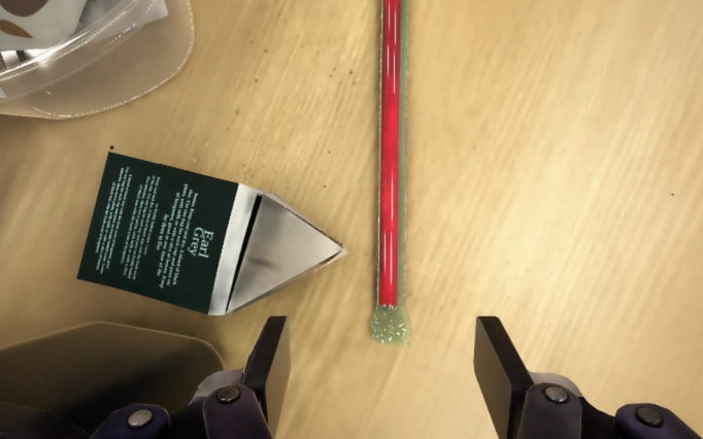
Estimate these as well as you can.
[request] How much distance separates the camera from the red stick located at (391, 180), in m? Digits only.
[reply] 0.282
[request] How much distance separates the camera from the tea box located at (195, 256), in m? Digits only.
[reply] 0.236
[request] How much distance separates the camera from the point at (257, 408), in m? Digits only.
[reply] 0.103
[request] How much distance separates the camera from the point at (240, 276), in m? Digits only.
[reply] 0.236
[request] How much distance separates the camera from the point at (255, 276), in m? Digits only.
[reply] 0.236
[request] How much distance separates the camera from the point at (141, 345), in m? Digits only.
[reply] 0.246
